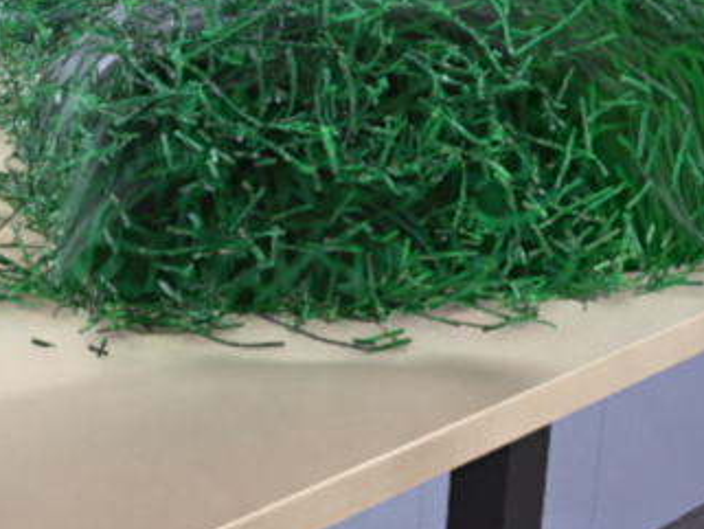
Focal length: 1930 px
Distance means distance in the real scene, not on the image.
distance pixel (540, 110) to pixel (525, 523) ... 0.336 m
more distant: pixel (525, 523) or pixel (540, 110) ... Pixel (525, 523)
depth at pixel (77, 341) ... 0.778 m
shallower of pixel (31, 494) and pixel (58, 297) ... Pixel (31, 494)
